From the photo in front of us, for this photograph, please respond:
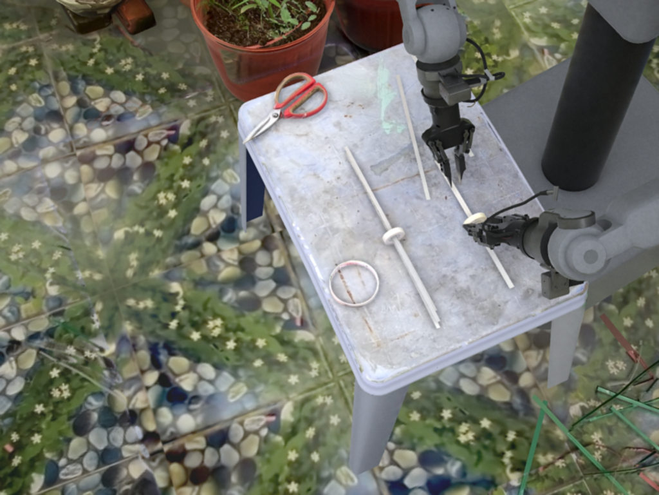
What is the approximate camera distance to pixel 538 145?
85.14 inches

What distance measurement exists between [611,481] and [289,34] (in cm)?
127.0

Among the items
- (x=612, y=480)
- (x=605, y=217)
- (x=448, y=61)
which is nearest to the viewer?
(x=605, y=217)

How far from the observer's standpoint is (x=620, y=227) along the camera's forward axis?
1.486 metres

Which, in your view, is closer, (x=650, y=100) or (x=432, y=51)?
(x=432, y=51)

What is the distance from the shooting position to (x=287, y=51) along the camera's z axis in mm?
2319

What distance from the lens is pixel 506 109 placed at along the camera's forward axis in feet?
7.243

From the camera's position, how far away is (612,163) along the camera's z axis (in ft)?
7.008

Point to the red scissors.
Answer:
[268, 119]

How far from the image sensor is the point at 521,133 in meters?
2.178

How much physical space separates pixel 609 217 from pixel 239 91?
1.229 m

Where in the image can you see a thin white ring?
(360,304)

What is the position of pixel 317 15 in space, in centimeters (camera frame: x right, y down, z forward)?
(-2.9, -57.3, 244.3)

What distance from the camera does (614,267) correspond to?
2036 mm

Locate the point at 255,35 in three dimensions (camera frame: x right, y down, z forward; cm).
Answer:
(-18.0, -51.7, 242.0)

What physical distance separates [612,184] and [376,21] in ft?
2.430

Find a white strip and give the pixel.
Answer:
[415,147]

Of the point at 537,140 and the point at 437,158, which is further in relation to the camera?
the point at 537,140

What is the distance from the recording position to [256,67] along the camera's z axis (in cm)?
236.5

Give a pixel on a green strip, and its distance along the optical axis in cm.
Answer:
(576, 443), 213.1 cm

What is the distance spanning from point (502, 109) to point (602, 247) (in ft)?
2.575
